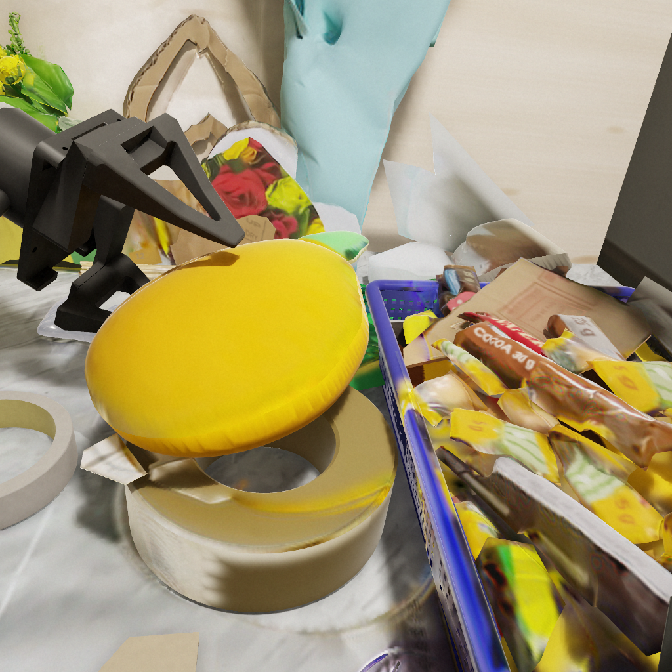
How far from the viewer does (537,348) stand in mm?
311

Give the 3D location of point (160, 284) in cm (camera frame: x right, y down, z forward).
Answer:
(-9.3, -2.7, 28.6)

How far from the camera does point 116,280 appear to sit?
358mm

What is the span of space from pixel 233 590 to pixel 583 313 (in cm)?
27.8

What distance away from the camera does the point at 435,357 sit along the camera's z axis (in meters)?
0.329

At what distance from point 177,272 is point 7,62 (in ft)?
1.079

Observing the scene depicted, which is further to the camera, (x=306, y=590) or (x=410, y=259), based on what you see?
(x=410, y=259)

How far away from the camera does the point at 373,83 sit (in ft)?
1.605

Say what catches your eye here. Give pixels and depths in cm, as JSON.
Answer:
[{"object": "long brown snack bar", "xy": [598, 415], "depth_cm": 24.6}, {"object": "wrapped sweet", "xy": [470, 430], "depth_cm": 25.6}, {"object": "blue plastic basket", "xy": [462, 571], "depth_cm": 19.9}, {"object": "white paper", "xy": [471, 199], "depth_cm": 58.6}]

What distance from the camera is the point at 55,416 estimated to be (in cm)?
32.4

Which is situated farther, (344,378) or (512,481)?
(344,378)

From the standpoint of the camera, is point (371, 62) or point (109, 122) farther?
point (371, 62)

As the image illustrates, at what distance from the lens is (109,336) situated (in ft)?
0.849

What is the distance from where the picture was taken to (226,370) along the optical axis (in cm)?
24.8

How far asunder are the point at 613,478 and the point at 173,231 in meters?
0.449

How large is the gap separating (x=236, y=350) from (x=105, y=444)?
0.081m

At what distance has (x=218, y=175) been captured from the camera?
0.522 meters

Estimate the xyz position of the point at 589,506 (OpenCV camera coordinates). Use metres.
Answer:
(0.112, 0.076, 0.239)
